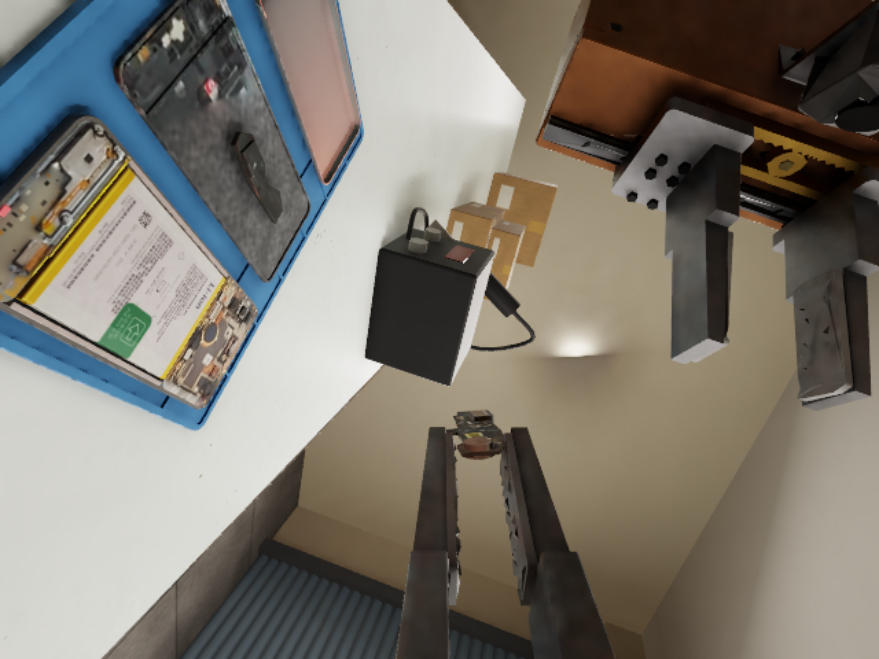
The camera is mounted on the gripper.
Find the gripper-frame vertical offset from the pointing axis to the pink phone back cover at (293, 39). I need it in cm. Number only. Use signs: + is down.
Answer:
-10.5
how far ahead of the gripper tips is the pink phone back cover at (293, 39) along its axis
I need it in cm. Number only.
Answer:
22.8
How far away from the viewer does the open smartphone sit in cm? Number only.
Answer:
19.6
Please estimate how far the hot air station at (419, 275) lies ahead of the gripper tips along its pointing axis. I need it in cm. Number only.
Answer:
40.6
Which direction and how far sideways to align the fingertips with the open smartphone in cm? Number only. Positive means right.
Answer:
-14.9
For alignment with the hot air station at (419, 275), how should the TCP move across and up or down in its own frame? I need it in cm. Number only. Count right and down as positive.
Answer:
[-3.5, 12.7]
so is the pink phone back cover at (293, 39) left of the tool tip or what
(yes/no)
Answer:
Yes.
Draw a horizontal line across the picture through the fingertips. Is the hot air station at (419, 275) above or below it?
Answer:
Above.
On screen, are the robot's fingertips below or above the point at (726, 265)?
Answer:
Below.
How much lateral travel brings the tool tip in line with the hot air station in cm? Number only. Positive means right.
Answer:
-3.5
